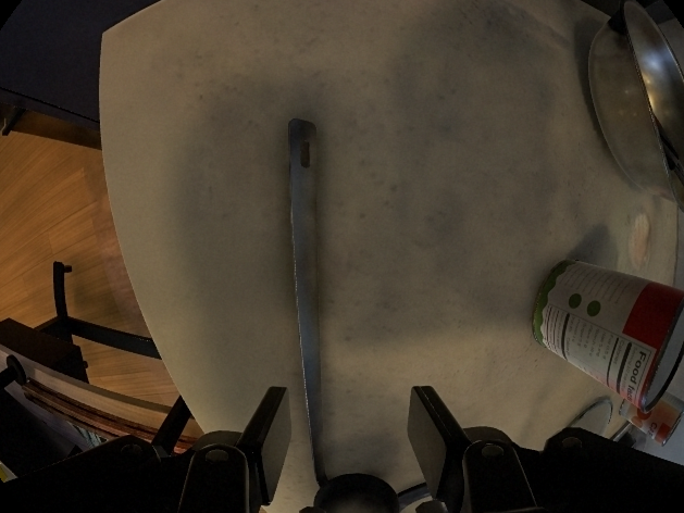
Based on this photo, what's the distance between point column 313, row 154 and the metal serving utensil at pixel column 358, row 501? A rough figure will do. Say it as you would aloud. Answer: Twenty-six centimetres
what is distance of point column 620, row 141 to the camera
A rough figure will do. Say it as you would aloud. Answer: Thirteen centimetres
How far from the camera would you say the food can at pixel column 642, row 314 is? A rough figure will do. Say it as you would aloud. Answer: Nine centimetres
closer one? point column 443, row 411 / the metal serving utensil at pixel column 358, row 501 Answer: Point column 443, row 411
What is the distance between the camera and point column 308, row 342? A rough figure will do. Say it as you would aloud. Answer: Fifteen centimetres
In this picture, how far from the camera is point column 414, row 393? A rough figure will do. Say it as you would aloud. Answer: Eight centimetres
